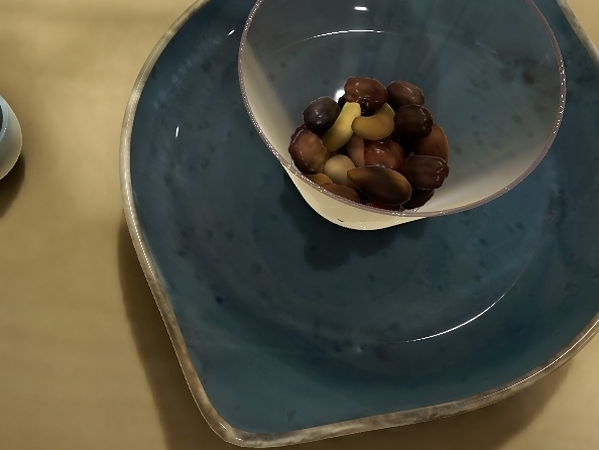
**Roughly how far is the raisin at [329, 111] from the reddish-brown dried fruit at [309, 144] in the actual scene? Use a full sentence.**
The direct distance between the raisin at [329, 111] and the reddish-brown dried fruit at [309, 144] works out to 16mm.

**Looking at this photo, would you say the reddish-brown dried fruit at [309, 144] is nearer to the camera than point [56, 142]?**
yep

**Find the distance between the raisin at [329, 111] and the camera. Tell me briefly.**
Measured from the camera, the raisin at [329, 111] is 194mm away.

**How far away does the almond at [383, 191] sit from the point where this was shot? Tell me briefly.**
The almond at [383, 191] lies at roughly 184mm from the camera.

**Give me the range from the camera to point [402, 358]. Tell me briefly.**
Point [402, 358] lies at roughly 184mm from the camera.

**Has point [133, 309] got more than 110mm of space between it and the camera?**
yep

